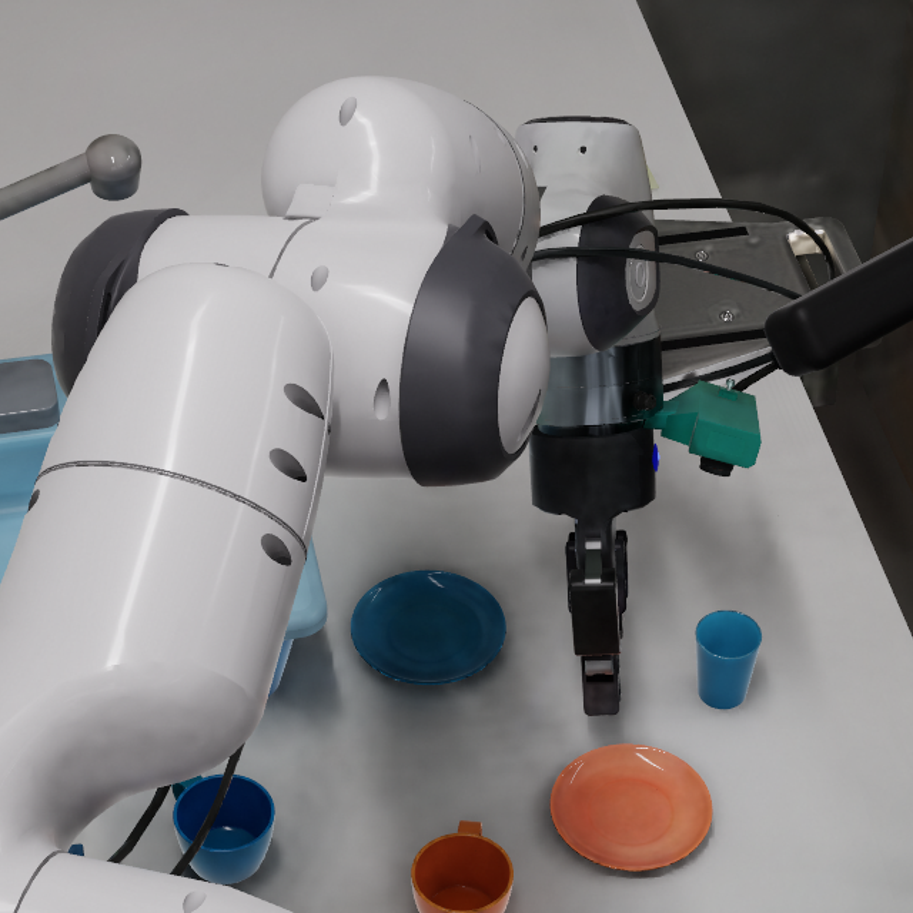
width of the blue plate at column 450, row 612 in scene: 0.3 ft
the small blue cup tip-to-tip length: 0.2 ft
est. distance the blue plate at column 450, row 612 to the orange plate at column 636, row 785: 0.6 ft
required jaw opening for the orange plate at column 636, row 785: 0.3 ft
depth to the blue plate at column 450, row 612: 6.3 ft
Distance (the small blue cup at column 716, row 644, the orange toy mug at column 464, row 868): 0.8 ft
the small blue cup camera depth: 6.1 ft
